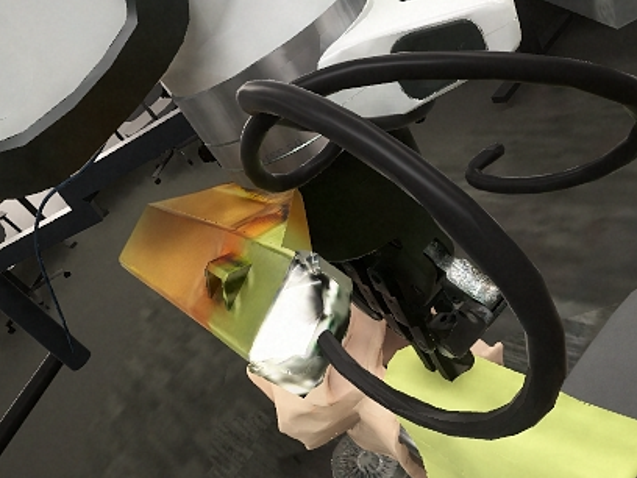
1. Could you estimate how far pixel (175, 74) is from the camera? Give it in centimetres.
approximately 20.0 cm
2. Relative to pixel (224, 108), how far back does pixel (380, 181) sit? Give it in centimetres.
approximately 3.2 cm
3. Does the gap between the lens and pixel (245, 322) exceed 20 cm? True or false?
false
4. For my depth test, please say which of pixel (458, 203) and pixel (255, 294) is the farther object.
pixel (255, 294)
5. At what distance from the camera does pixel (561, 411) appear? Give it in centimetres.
approximately 29.3 cm
